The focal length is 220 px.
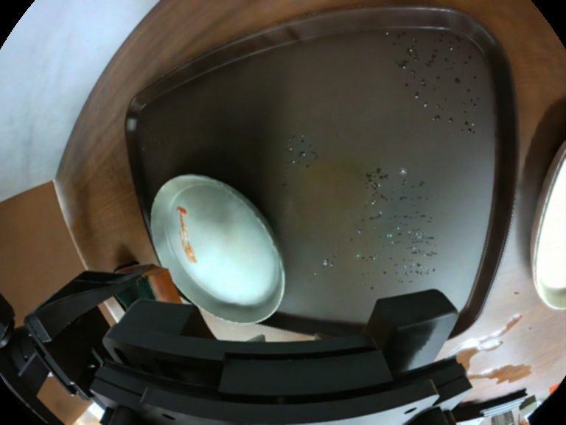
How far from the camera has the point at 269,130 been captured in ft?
0.59

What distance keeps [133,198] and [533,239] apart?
484 millimetres

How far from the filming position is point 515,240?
0.12m

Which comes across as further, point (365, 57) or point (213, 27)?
point (213, 27)

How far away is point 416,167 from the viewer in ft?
0.47

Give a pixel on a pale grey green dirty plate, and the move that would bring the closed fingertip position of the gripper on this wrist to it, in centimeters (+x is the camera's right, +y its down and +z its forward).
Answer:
(206,235), offset (-9.1, -6.3, 10.2)

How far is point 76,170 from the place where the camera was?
388 millimetres

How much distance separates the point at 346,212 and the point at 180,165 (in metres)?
0.18

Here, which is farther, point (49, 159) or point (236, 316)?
point (49, 159)

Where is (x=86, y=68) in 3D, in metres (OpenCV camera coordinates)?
(-0.317, -0.231, 0.209)

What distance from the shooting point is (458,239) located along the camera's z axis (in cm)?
14.6

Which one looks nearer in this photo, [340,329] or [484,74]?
[484,74]

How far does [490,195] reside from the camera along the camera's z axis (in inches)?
4.89

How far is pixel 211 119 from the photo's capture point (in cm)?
19.6

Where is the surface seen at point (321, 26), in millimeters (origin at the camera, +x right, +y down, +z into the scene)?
(29, -138, 125)

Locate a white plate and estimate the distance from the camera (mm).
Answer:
(535, 227), 100 mm

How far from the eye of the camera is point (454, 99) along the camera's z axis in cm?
11.5

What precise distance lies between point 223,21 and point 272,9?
0.170 feet

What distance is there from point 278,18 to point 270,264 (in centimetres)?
23.2
